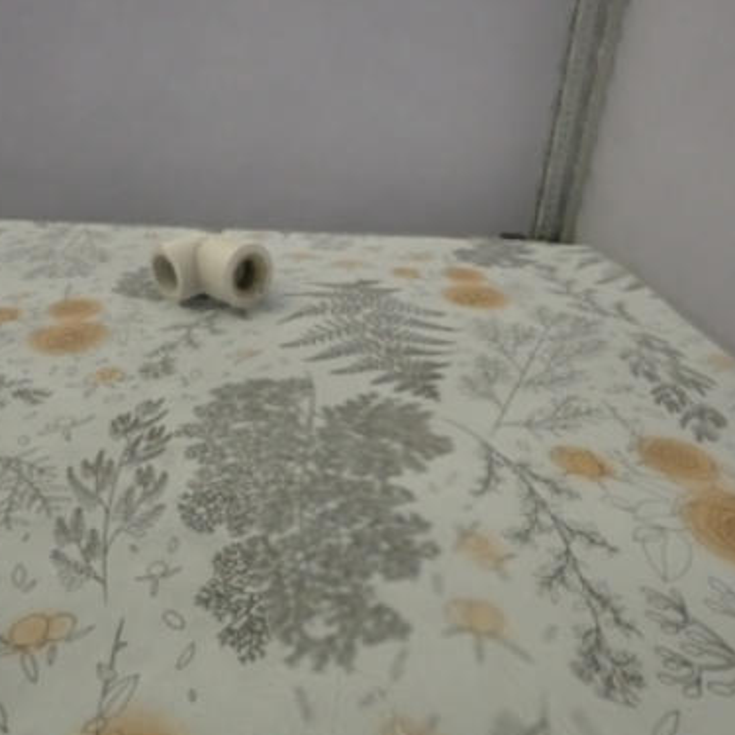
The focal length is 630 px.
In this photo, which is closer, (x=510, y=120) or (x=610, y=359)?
(x=610, y=359)

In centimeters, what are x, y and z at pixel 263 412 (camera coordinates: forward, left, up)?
(26.4, 4.4, -1.9)

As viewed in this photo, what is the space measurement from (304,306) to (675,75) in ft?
0.881

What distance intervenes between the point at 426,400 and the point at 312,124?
0.350 meters

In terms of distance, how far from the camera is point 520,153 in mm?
558

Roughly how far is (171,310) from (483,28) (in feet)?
1.140

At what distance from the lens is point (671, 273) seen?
1.315ft

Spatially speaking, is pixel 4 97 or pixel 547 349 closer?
pixel 547 349

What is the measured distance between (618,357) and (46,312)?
1.018 ft

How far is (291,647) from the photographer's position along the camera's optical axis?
162mm

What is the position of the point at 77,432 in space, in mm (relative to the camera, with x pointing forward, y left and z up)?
(240, 115, -26)

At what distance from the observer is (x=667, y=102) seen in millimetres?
417

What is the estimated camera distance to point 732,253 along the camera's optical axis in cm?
34.4

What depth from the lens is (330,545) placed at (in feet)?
0.645

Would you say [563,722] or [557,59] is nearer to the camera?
[563,722]

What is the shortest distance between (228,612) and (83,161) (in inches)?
19.97

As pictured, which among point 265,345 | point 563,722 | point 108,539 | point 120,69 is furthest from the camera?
point 120,69

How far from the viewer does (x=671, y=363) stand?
329 millimetres

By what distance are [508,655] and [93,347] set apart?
24.0 cm

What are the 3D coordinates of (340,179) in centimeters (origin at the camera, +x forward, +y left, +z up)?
(56.5, 2.6, 16.7)

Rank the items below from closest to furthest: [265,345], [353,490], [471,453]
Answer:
[353,490] < [471,453] < [265,345]

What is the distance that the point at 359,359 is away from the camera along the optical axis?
0.314 m

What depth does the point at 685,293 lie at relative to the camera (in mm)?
385
